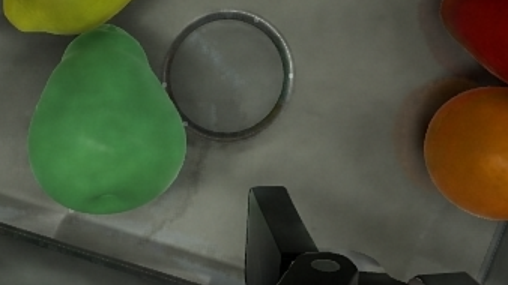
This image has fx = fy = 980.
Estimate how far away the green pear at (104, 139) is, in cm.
29.5
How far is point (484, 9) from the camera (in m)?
0.290
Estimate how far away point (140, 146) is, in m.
0.276
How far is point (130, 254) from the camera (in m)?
0.327
